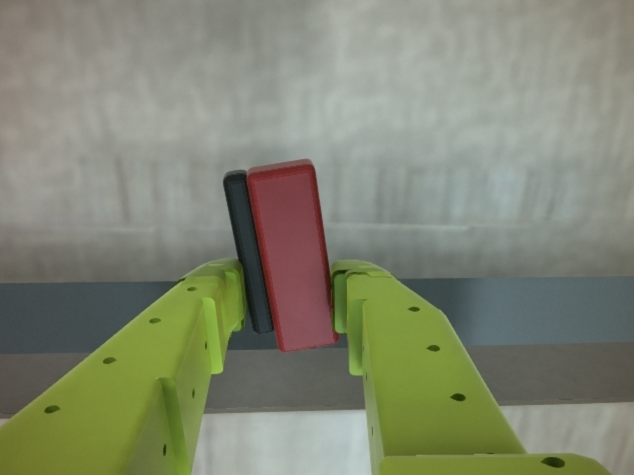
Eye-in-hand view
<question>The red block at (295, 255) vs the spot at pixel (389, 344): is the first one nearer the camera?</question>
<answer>no</answer>
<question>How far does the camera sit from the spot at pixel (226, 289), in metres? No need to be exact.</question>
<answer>0.10m</answer>
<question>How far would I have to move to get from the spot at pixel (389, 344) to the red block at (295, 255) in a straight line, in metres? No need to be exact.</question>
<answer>0.03m</answer>
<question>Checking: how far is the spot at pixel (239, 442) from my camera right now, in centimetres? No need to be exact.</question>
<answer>13cm</answer>
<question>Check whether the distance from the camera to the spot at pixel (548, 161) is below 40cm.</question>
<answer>yes</answer>
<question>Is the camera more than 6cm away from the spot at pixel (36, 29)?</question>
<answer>yes</answer>
